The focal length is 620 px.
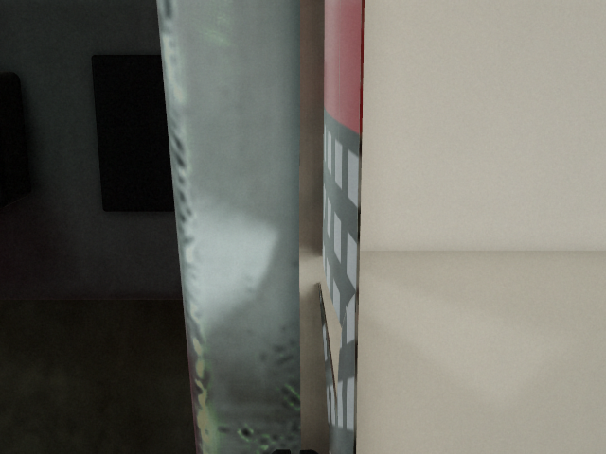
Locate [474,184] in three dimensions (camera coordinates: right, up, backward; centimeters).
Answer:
(4.1, 1.0, -15.1)

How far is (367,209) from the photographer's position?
15.1 cm

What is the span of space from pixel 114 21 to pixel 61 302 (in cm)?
52.1

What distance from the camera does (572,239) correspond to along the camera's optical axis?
0.16 meters

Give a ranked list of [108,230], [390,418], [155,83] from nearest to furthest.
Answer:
[390,418]
[155,83]
[108,230]

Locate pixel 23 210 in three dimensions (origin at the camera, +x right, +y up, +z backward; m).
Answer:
(-0.370, 0.022, -0.815)

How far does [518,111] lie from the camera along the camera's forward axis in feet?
0.48

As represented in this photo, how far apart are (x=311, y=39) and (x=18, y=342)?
3.577 ft

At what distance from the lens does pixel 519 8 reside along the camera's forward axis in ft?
0.46

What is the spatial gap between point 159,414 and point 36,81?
63.0 cm

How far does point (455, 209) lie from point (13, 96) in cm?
73.0

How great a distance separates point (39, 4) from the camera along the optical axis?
2.466ft

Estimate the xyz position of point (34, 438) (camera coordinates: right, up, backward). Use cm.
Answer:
(-49.0, -38.6, -112.5)

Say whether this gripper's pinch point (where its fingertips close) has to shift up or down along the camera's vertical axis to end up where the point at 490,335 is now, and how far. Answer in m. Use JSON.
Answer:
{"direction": "up", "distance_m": 0.020}

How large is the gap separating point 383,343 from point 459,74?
0.07m

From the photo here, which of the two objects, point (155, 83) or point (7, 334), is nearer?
point (155, 83)

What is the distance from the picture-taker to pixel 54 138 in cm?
79.2

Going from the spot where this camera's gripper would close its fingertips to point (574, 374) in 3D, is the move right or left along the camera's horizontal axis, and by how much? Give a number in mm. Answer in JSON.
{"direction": "right", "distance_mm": 64}

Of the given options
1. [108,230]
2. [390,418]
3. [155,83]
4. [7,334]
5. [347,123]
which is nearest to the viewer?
[347,123]

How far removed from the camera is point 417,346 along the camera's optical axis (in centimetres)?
14.7

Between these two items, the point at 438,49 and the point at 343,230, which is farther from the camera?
the point at 438,49

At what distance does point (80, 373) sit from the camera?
109.5cm

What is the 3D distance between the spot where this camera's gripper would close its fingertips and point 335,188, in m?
0.05

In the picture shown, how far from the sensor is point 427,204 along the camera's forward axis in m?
0.15

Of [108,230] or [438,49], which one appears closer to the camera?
[438,49]

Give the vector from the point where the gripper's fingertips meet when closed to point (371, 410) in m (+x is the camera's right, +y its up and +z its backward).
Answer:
(0.017, 0.004, -0.029)
